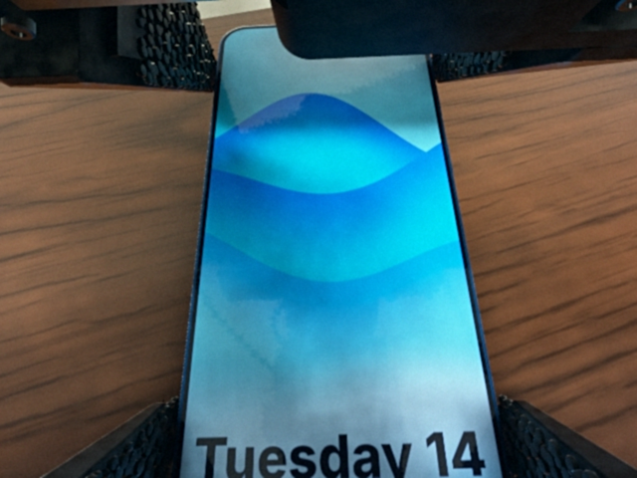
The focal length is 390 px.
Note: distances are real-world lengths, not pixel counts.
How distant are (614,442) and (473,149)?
0.121m

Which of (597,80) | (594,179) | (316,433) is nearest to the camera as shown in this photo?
(316,433)

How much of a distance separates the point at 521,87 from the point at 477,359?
174 mm

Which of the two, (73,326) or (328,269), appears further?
(73,326)

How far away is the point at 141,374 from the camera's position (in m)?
0.120

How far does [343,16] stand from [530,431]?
85 mm

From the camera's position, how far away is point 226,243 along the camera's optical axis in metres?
0.111

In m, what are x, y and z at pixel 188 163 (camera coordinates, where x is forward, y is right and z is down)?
(0.176, -0.058, -0.034)

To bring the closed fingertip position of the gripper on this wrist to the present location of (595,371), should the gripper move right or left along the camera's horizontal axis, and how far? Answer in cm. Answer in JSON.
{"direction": "right", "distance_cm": 8.0}

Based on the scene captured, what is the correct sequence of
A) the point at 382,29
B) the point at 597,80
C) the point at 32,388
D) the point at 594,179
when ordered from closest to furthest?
the point at 382,29
the point at 32,388
the point at 594,179
the point at 597,80

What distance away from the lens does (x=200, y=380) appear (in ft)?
0.317

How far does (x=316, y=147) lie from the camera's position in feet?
0.404

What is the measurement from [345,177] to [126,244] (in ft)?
0.294

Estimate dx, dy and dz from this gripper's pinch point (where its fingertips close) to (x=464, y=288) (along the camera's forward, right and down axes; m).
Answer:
(0.009, 0.034, -0.031)

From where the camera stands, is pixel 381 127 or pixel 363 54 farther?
pixel 381 127

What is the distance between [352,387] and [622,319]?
0.099 meters

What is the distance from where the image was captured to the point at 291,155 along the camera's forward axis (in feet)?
0.402

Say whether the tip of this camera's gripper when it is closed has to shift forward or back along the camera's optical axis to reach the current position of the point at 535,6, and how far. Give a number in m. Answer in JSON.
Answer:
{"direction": "back", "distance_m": 0.039}

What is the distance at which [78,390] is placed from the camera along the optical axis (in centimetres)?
11.8

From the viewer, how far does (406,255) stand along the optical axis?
108 mm

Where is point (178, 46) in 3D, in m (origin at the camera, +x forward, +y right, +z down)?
(0.109, -0.039, -0.054)

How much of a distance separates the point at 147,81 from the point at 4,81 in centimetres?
2.7

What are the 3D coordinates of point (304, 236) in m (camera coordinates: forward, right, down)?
(0.111, -0.004, -0.001)

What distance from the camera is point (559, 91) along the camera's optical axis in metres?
0.208

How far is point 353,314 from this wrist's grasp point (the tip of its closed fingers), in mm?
26

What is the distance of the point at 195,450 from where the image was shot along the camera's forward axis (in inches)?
3.56

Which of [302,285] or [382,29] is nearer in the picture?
[382,29]
